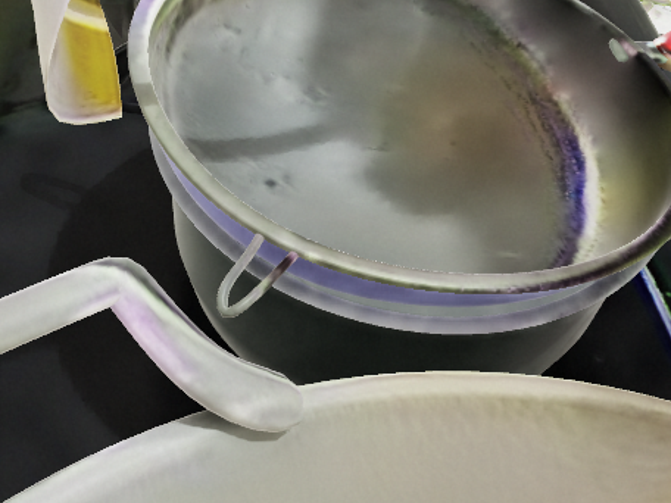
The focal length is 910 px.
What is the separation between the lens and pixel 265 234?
21.4 cm

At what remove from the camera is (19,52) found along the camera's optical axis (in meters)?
0.385

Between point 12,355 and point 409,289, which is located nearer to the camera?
point 409,289

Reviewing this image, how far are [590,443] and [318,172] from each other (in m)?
0.127

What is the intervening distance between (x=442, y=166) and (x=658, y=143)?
67mm

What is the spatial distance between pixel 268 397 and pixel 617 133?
170mm

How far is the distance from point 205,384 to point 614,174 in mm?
166

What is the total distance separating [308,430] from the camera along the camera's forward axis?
0.185 m

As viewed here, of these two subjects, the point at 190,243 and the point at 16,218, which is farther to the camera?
the point at 16,218

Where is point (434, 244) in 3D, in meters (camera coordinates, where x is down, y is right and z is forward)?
(-0.002, 0.029, 0.267)

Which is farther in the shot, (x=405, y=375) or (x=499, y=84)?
(x=499, y=84)

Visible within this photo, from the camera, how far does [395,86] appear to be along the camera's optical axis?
315 mm

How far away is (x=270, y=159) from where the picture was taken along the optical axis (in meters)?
0.282

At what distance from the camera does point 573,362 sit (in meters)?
0.318

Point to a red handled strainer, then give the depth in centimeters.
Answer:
(499,111), 31.0 centimeters

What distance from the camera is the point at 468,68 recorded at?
1.052ft

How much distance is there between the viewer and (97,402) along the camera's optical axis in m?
0.288

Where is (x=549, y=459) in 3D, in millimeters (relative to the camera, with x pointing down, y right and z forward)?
(44, 45, 195)
